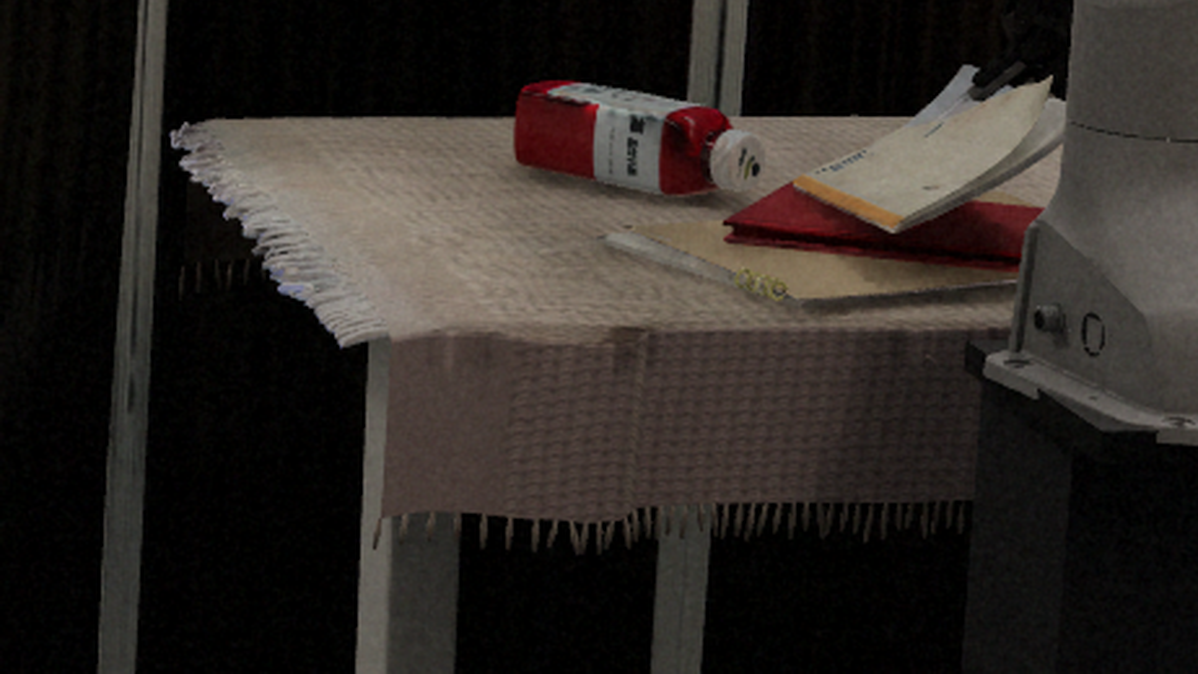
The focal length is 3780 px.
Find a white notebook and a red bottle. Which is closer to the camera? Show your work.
White notebook: at (875, 187), depth ≈ 236.2 cm
Red bottle: at (566, 141), depth ≈ 260.0 cm
Compare the depths: 236.2 < 260.0
Closer: white notebook
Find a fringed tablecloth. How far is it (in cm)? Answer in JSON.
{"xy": [543, 397], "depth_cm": 216.0}
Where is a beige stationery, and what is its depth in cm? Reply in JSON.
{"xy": [844, 283], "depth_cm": 227.3}
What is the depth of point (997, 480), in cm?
210.9
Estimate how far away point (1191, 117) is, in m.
1.997
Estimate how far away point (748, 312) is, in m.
2.223
